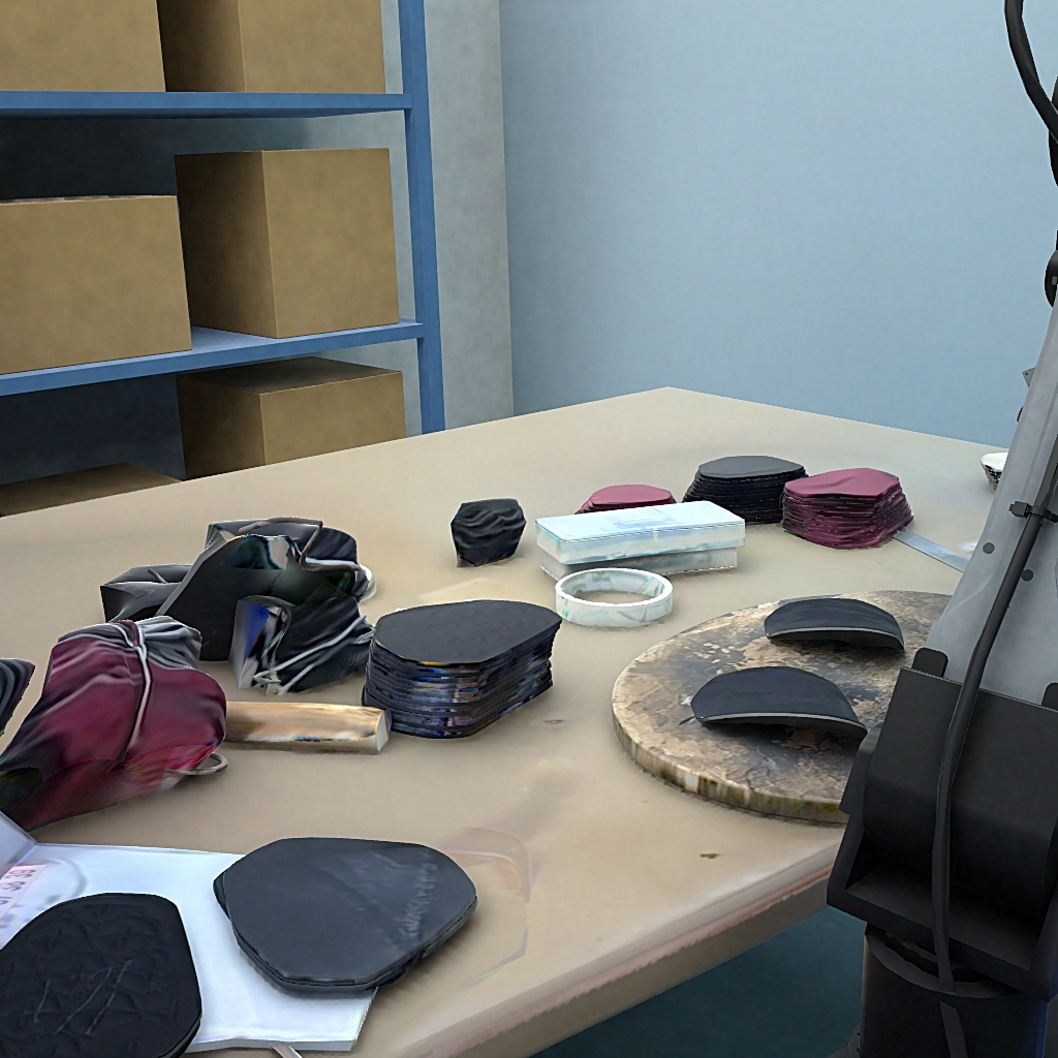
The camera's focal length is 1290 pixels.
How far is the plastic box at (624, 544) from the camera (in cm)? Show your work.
Real span: about 17.1 cm
Opposite edges: (540, 553), (744, 532)
Apparent span = sqrt((744 - 540)^2 + (553 - 532)^2) = 205 px
Depth = focal length * real span / apparent span = 1290 * 17.1 / 205 = 107.6 cm
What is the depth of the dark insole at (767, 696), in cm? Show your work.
Real span: about 9.1 cm
Opposite edges: (699, 690), (850, 704)
Apparent span = sqrt((850 - 699)^2 + (704 - 690)^2) = 152 px
Depth = focal length * real span / apparent span = 1290 * 9.1 / 152 = 77.2 cm
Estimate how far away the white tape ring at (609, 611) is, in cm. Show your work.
Real span: about 8.7 cm
Opposite edges: (555, 598), (671, 598)
Apparent span = 671 - 555 = 116 px
Depth = focal length * real span / apparent span = 1290 * 8.7 / 116 = 96.7 cm
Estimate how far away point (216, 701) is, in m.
0.73
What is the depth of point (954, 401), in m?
2.62
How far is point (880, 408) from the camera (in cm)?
276.6
